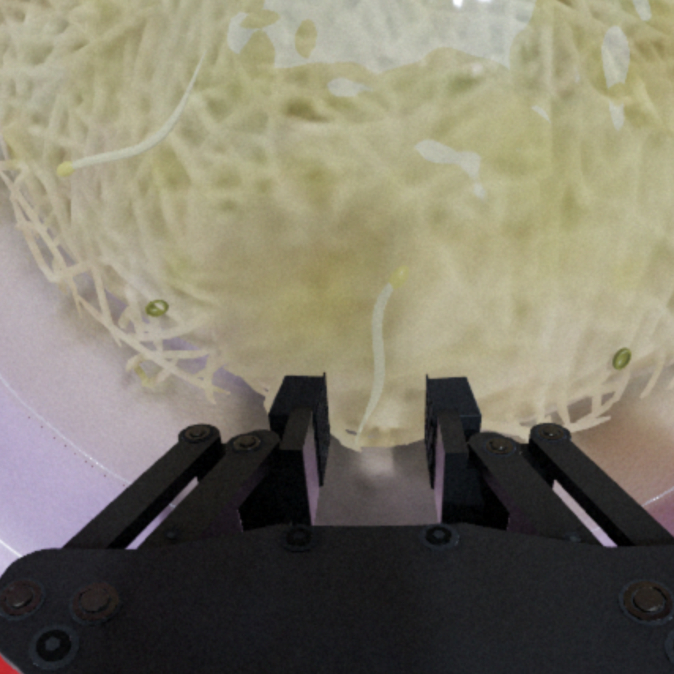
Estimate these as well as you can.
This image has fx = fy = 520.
what is distance of the surface at x=295, y=411 to the camera
Use inches. A rough figure will do.
About 4 inches.
What's the camera's distance to the surface at x=433, y=483 (inches)? A rough figure will do.
It's roughly 4 inches from the lens.
How far apart, point to point, are the surface at x=433, y=483 and the surface at x=209, y=510 (inches)? A rough figure will do.
I'd say 2 inches.
Is the surface at x=248, y=509 in excess of 4.6 inches from the lens? True or false?
false
What is the depth value of the surface at x=232, y=509 (inches)? A rough figure will do.
Close to 3 inches.
